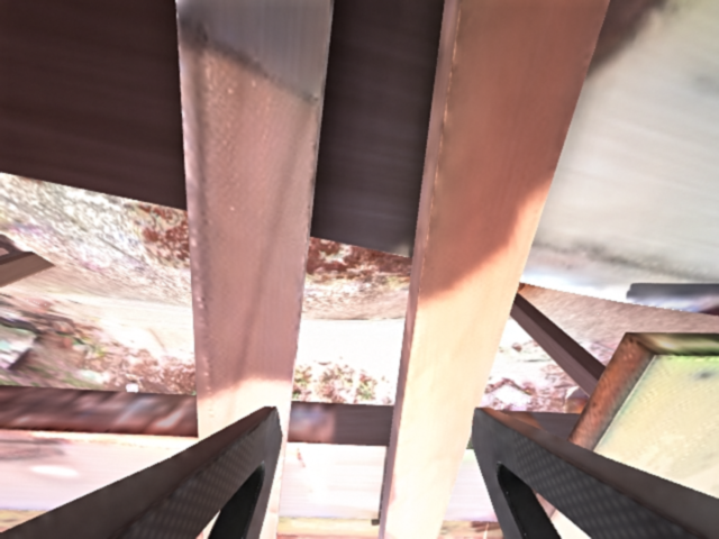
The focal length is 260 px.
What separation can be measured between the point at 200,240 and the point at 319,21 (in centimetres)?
7.3

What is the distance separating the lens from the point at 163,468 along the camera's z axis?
0.041 meters

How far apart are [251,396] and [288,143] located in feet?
0.368

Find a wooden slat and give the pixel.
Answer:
[482,73]

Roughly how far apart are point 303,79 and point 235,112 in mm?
22

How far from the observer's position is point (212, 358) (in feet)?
0.364

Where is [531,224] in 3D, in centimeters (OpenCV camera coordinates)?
(5.9, -1.5, 8.7)

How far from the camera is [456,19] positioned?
2.57 inches

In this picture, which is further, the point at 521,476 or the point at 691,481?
the point at 691,481

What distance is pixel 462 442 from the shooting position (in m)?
0.137

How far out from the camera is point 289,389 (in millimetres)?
119

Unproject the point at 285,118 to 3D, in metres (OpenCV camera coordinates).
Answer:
(-0.021, -0.044, 0.074)

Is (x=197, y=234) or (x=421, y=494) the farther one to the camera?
(x=421, y=494)

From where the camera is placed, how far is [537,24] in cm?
6.5

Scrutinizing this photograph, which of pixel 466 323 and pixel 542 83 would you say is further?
pixel 466 323

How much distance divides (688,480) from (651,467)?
0.103 ft

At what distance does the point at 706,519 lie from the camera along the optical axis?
30 millimetres

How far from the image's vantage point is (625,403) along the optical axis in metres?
0.120
